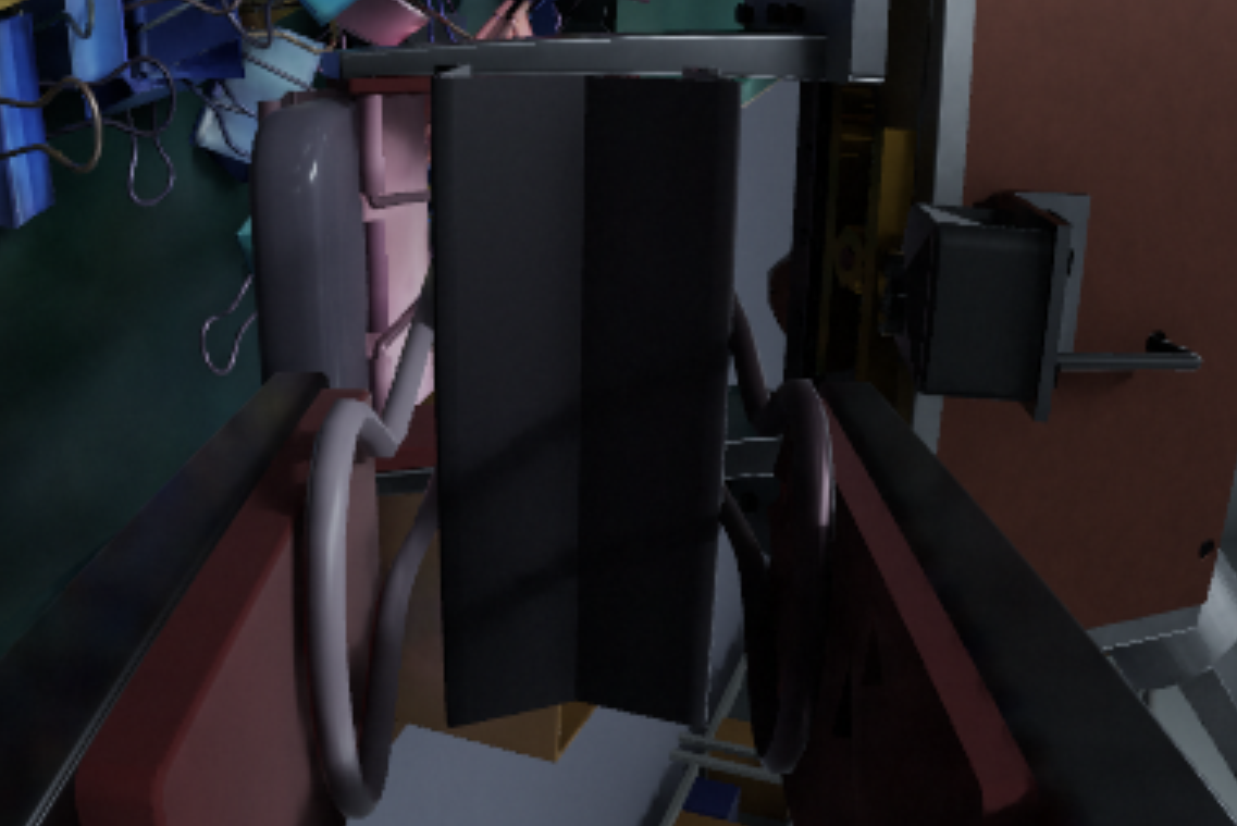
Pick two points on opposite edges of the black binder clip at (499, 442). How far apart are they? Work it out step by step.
Actual size ~ 2.5 cm
Edge pixels: (314, 442), (829, 442)
Apparent size = 829 - 314 = 515 px
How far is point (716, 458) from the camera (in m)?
0.09
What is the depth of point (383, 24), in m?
0.44
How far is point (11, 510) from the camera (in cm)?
33.7
